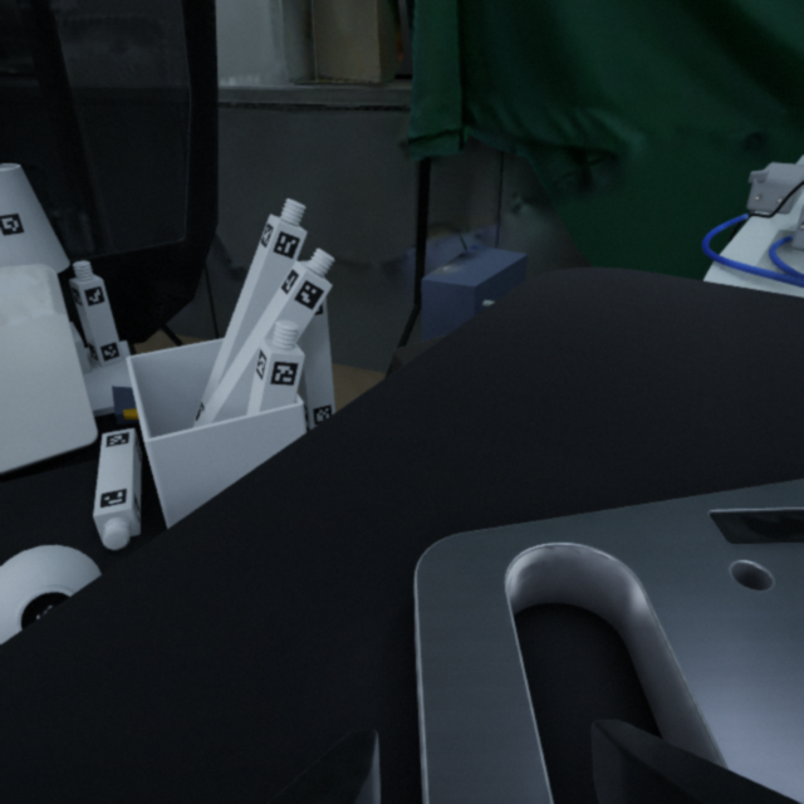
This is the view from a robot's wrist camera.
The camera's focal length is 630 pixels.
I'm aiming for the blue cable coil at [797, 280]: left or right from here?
Right
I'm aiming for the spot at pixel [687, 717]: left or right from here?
Right
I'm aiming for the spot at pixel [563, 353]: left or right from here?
Right
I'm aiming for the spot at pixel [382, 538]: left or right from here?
Left
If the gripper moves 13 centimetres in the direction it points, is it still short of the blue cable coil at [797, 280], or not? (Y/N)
Y
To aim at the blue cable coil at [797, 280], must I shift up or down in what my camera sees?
Up
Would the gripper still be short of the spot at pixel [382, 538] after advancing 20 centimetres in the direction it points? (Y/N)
N
